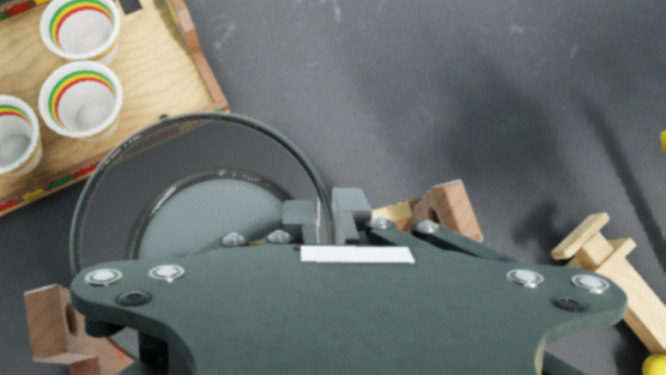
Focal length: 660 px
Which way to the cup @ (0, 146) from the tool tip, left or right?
left
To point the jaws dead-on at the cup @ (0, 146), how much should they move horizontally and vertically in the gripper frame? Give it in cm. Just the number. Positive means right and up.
[-15.3, -1.6]
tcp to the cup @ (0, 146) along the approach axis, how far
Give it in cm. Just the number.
15.4
